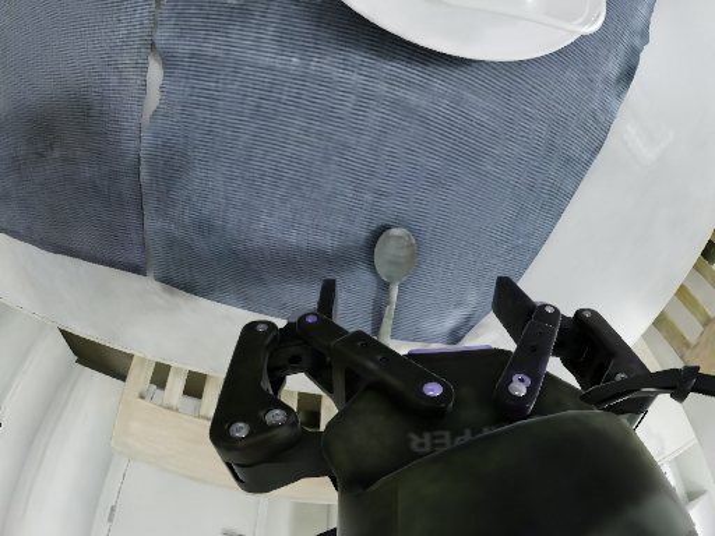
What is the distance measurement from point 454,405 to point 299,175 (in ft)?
0.58

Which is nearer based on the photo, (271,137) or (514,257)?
(271,137)

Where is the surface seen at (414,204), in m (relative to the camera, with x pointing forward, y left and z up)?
(0.217, -0.041, 0.045)

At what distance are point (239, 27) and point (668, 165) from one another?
37.7cm

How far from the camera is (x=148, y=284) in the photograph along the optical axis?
0.878 feet

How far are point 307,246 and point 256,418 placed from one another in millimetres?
177

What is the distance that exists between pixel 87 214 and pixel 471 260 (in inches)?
13.99

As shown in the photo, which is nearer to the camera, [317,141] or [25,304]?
[317,141]

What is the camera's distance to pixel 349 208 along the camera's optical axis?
0.22 meters

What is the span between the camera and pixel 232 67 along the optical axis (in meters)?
0.16

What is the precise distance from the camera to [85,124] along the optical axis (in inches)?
6.46

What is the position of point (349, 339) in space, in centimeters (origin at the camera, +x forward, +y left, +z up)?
(9.5, 0.2, -2.2)

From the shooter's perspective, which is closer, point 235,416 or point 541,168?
point 235,416

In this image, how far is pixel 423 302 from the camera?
0.28 m

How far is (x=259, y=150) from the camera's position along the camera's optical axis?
0.629ft

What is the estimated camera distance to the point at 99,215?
21.5 centimetres

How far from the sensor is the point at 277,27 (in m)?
0.14

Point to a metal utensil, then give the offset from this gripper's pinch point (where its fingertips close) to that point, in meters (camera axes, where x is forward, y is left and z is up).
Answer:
[401,261], offset (0.068, -0.002, 0.013)
